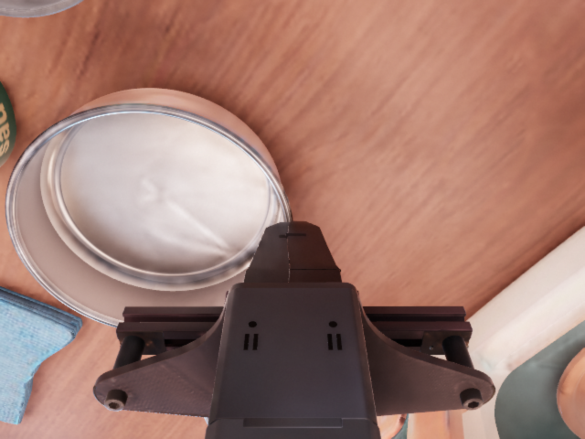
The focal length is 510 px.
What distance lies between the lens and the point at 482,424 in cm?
19.6

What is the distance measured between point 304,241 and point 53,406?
0.739ft

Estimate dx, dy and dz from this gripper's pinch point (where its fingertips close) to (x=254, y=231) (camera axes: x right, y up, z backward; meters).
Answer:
(-0.016, 0.003, -0.031)

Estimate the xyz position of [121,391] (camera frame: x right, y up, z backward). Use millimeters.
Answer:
(-43, -43, -129)

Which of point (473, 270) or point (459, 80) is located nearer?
point (459, 80)

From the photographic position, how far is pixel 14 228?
177 mm

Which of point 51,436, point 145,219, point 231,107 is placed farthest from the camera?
point 51,436

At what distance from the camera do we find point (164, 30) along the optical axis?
6.93 inches

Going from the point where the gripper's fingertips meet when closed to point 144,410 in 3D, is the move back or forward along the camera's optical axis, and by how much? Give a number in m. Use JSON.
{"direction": "back", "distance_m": 0.051}

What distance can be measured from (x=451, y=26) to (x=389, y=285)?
4.35 inches

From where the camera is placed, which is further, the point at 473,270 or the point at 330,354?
the point at 473,270

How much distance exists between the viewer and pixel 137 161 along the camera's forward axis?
0.641 ft

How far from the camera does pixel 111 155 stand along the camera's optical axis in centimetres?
19.4

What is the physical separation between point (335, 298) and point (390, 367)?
29 mm

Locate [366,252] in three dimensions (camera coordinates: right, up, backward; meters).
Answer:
(0.032, -0.014, -0.219)

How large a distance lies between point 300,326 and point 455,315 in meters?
0.066

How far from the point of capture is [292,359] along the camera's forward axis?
0.309 ft

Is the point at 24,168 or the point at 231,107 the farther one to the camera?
the point at 231,107

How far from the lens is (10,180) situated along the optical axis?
0.547 feet

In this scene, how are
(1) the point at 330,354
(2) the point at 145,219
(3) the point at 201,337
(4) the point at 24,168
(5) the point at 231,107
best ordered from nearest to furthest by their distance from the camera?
(1) the point at 330,354, (3) the point at 201,337, (4) the point at 24,168, (5) the point at 231,107, (2) the point at 145,219

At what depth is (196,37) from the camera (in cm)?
17.6

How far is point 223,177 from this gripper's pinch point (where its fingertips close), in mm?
40

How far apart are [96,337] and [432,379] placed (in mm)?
196

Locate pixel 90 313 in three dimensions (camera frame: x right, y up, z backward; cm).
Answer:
(-7.9, -3.7, -20.1)

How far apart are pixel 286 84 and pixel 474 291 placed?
0.121m

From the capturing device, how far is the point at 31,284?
250 millimetres

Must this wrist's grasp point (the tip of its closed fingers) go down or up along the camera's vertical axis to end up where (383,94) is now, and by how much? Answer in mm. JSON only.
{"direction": "up", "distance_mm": 52}
